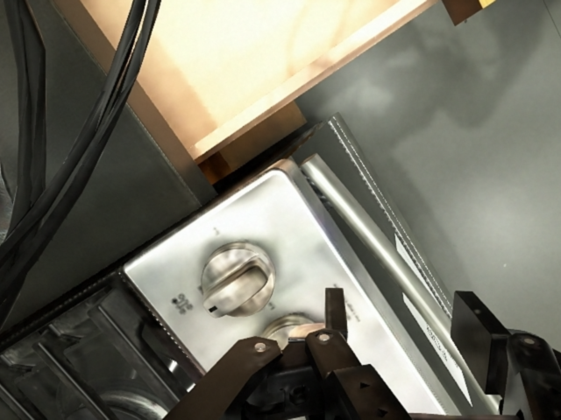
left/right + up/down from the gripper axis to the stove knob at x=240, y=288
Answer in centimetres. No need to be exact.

8 cm to the left, then 2 cm down

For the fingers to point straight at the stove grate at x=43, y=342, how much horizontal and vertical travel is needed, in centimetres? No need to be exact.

23 cm to the left, then 7 cm down

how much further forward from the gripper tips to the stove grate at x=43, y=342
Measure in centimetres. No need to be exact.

10 cm

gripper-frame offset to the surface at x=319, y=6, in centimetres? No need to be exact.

4 cm to the left, then 20 cm up, then 29 cm forward

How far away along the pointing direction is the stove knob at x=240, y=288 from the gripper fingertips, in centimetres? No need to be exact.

8 cm

